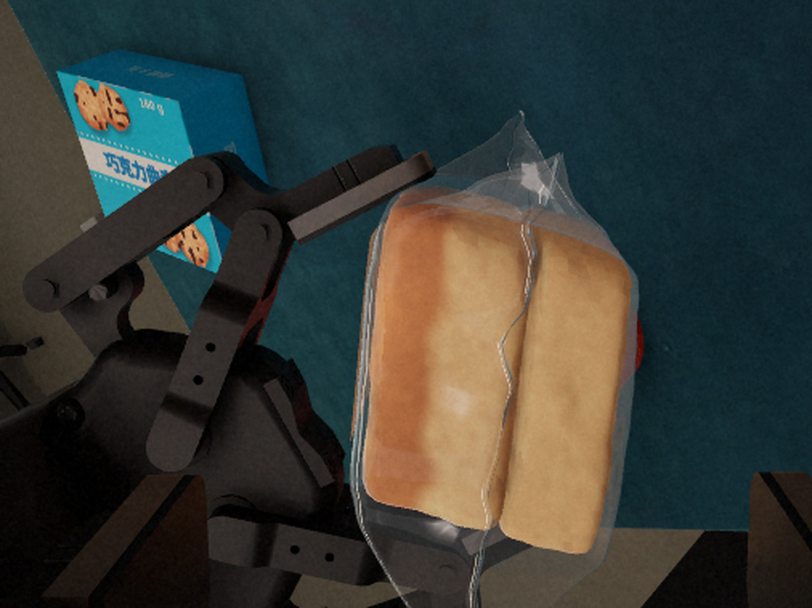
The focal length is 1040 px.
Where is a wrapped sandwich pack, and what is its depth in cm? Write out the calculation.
Position in the image: (506, 352)
Edge pixels: (358, 351), (635, 375)
Apparent span = √((635 - 358)² + (375 - 351)²) = 278 px
True span ≈ 5.7 cm
Distance from the camera = focal length · true span / apparent span = 1040 · 5.7 / 278 = 21.3 cm
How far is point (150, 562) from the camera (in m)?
0.123
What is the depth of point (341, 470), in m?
0.281
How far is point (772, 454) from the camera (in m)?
0.574
